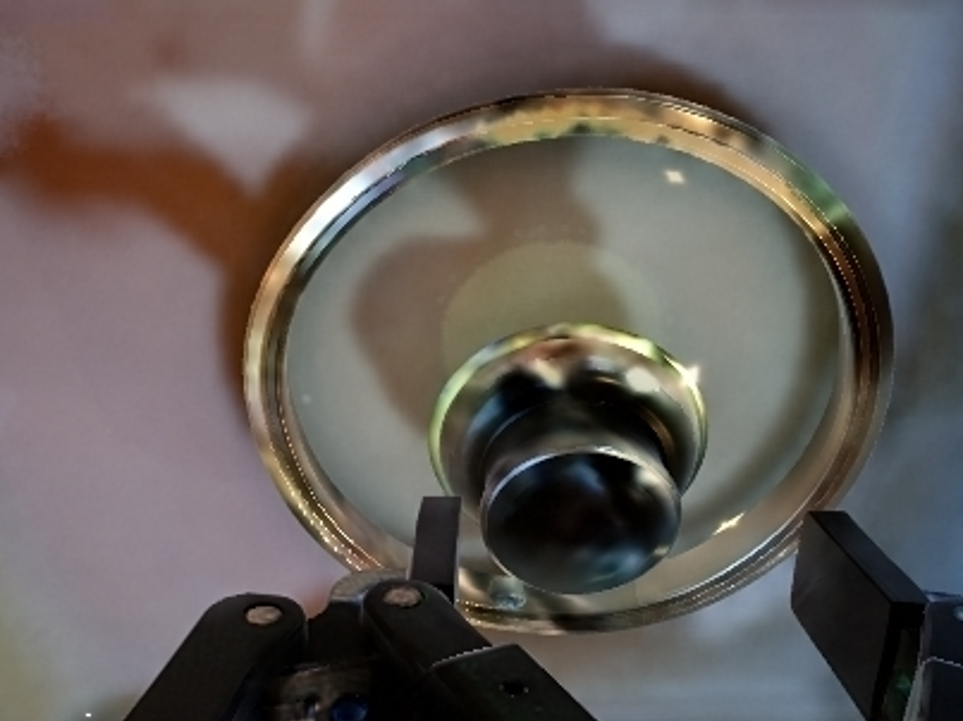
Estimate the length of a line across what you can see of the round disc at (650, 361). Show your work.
Real span ~ 15.1 cm
Edges: (244, 361), (893, 361)
Apparent span = 893 - 244 = 649 px
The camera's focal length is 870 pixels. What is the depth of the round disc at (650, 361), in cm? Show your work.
Depth = focal length * real span / apparent span = 870 * 15.1 / 649 = 20.2 cm
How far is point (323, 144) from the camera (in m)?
0.19
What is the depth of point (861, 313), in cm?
19.4
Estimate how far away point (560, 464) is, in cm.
17.4
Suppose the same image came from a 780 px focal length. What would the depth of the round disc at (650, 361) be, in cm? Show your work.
Depth = focal length * real span / apparent span = 780 * 15.1 / 649 = 18.1 cm
